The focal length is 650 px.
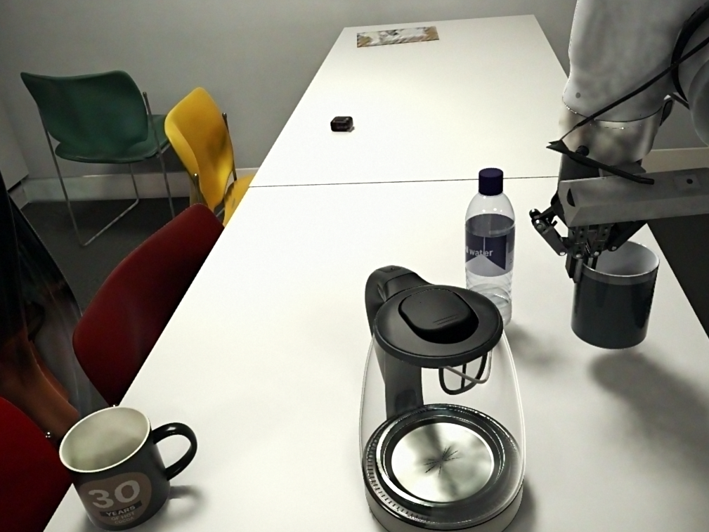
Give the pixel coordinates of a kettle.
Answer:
[422, 426]

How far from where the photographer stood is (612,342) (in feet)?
2.444

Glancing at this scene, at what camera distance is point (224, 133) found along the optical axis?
6.703 ft

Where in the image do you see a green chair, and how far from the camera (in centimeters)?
[132, 93], 232.5 centimeters

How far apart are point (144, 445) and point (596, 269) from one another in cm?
55.2

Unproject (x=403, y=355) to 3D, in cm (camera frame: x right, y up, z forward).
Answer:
(4.0, -7.2, 52.8)

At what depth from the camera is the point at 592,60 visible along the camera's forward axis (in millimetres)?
549

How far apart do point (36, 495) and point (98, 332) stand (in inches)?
9.11

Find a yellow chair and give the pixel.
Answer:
(199, 127)

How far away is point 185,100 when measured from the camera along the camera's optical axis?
1887 mm

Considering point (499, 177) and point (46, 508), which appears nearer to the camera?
point (499, 177)

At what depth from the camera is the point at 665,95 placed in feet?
1.892

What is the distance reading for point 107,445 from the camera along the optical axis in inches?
27.81

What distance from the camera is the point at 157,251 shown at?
1.163 m

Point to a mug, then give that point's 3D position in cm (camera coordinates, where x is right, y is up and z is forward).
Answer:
[619, 280], at (28.7, -1.6, 70.3)

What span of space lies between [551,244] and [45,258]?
1.047 metres

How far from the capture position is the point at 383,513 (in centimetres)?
61.9

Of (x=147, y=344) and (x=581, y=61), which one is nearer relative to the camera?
(x=581, y=61)

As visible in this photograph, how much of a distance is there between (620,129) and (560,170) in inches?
3.59

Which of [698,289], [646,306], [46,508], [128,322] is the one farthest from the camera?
[698,289]

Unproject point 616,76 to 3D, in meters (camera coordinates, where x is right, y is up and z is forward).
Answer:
(0.220, 0.159, 0.545)

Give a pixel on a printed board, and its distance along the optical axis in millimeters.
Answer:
(378,35), 2444 millimeters

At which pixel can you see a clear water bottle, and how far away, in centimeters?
(497,267), 81.6 centimeters
